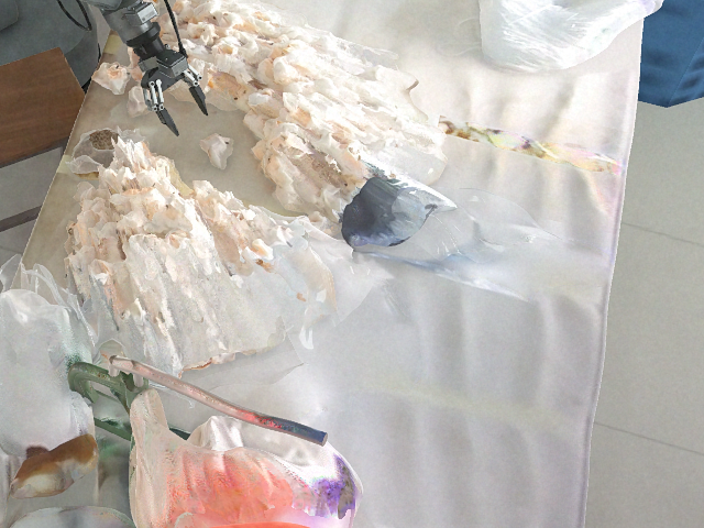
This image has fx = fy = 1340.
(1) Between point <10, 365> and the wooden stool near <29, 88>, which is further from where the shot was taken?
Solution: The wooden stool near <29, 88>
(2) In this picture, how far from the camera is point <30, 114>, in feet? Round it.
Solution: Approximately 10 feet
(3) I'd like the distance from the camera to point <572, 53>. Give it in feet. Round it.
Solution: Approximately 9 feet
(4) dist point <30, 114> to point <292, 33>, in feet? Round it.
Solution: Approximately 2 feet
